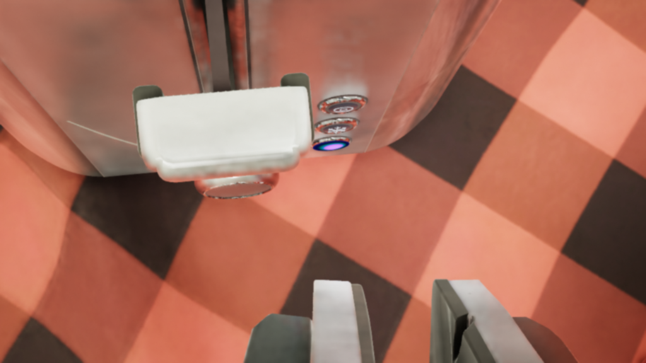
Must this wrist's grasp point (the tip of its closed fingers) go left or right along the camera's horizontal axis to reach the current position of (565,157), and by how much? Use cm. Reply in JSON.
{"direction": "right", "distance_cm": 7.8}

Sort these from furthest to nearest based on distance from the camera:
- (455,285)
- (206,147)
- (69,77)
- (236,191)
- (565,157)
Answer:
(565,157), (236,191), (69,77), (206,147), (455,285)

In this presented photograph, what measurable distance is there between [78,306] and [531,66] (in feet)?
0.586

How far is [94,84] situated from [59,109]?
18 millimetres

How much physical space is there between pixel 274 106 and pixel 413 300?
159 millimetres

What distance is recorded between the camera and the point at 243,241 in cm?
26.8

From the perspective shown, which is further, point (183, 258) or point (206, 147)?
point (183, 258)

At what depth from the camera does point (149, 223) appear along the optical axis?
0.260 meters

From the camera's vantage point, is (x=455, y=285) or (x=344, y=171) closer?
(x=455, y=285)

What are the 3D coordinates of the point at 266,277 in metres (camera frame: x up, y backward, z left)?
(-0.033, -0.267, 0.019)

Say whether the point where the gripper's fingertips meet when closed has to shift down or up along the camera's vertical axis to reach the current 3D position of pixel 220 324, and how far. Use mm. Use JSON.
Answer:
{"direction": "down", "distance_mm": 26}

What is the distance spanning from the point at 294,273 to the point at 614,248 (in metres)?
0.115

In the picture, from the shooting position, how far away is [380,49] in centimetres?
16.4

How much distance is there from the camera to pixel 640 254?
0.280 meters

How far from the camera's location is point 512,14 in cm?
28.0

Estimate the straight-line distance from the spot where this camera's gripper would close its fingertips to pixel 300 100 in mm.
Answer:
43

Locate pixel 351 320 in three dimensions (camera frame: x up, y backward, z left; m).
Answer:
(-0.015, -0.087, -0.003)

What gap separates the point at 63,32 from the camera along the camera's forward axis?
5.46 inches

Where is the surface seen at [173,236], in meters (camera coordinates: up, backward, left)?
(-0.019, -0.265, 0.051)

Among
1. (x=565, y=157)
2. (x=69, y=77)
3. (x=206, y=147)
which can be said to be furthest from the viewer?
(x=565, y=157)

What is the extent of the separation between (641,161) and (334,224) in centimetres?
11.5

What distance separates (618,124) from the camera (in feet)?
0.933

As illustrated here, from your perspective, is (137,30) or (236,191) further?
(236,191)

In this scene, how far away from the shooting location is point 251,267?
0.268 meters

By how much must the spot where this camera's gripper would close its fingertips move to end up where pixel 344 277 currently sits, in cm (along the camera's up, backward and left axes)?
(-1.1, -16.2, 0.2)

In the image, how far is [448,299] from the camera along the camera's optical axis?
94mm
